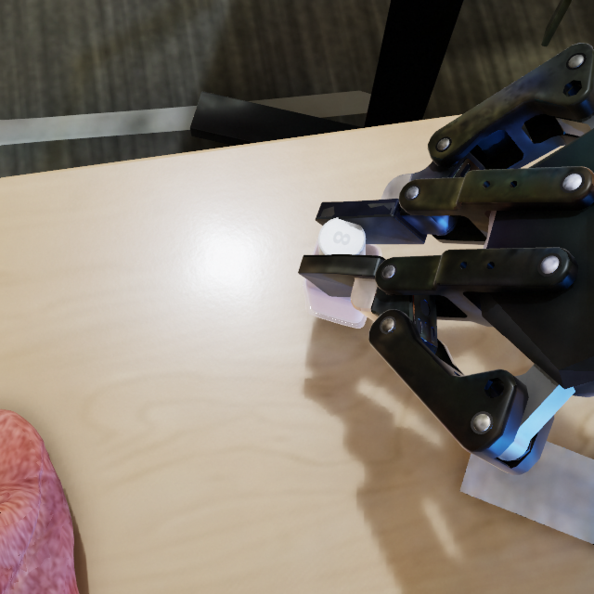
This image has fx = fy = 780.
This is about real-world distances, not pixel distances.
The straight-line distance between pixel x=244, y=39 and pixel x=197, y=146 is 0.7 feet.
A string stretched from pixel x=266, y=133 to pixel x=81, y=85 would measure 1.1 feet.
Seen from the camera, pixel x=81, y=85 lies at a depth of 4.0 feet.
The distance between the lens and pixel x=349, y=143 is 1.3 feet.
